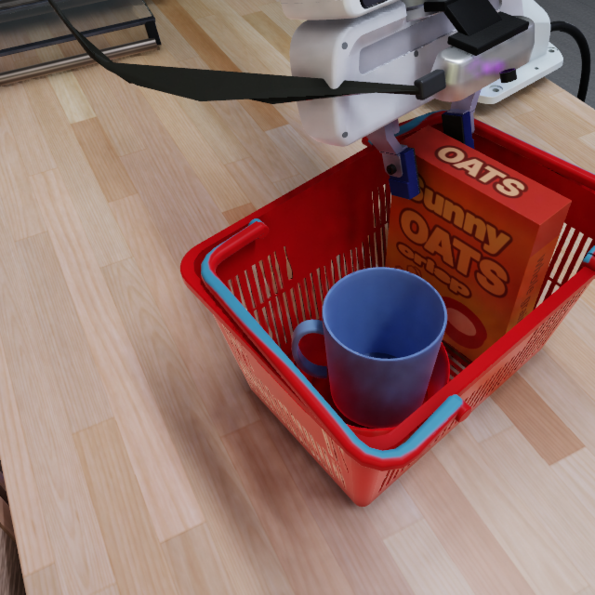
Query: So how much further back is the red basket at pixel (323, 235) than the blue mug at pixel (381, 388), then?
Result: Roughly 7.2 cm
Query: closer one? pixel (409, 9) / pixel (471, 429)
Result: Pixel (409, 9)
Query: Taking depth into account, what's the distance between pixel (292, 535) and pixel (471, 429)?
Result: Roughly 16.5 cm
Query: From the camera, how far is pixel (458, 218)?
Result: Roughly 47.0 cm
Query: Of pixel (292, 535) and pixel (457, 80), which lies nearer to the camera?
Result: Pixel (457, 80)
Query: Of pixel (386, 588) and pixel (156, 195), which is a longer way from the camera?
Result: Pixel (156, 195)
